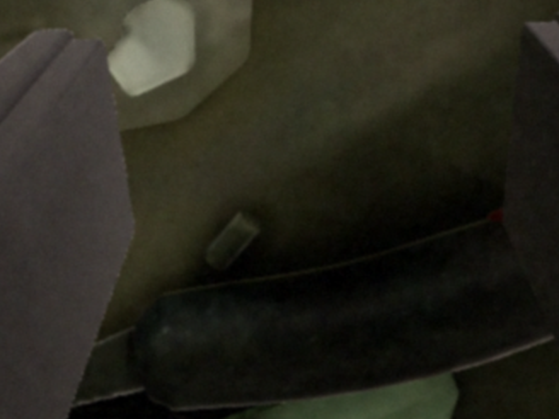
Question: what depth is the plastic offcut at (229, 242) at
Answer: About 8.4 inches.

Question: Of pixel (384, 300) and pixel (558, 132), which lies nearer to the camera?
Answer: Pixel (558, 132).

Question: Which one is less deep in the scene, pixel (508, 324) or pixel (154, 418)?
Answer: Pixel (508, 324).

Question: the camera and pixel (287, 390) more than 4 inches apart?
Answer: Yes.

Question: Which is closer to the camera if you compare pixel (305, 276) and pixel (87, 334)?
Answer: Pixel (87, 334).

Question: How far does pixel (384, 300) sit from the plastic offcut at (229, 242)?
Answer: About 1.8 inches.

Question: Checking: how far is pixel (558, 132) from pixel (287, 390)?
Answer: About 6.4 inches.

